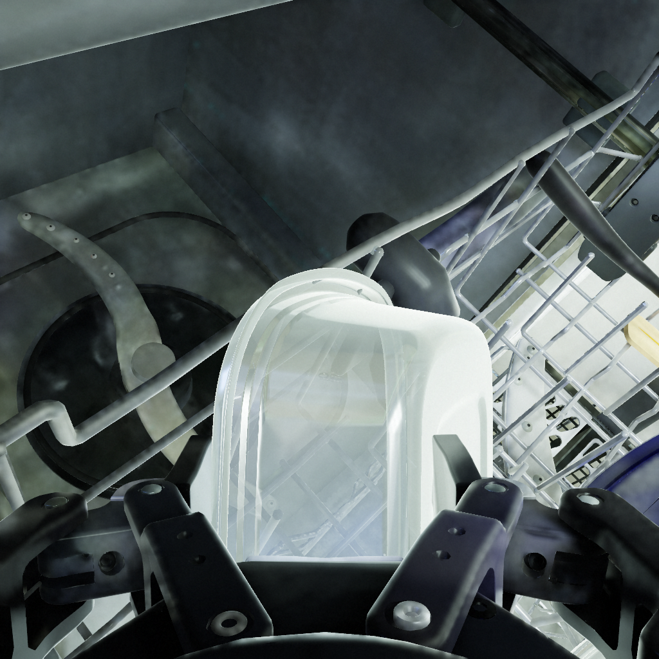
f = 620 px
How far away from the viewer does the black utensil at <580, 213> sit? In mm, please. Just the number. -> 395
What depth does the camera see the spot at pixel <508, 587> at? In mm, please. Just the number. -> 135
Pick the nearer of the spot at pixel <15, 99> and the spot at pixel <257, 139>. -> spot at pixel <15, 99>
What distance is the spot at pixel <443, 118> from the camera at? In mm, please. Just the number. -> 618
